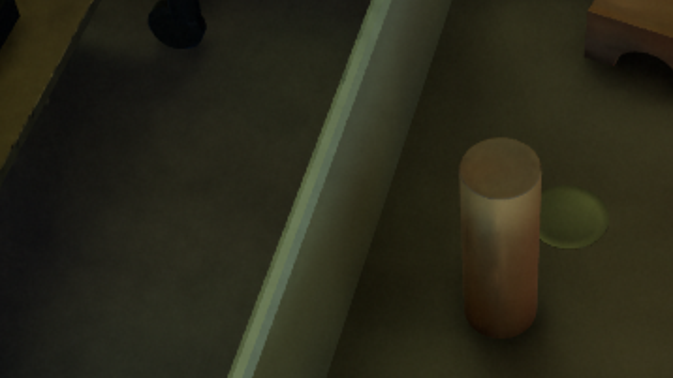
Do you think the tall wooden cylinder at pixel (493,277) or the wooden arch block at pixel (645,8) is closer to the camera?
tall wooden cylinder
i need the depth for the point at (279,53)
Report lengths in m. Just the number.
1.304
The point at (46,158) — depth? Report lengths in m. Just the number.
1.248
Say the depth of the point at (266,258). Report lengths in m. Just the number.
1.156
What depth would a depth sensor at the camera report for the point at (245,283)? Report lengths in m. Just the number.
1.143
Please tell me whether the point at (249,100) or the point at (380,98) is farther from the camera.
point at (249,100)
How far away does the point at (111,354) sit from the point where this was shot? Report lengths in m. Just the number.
1.110
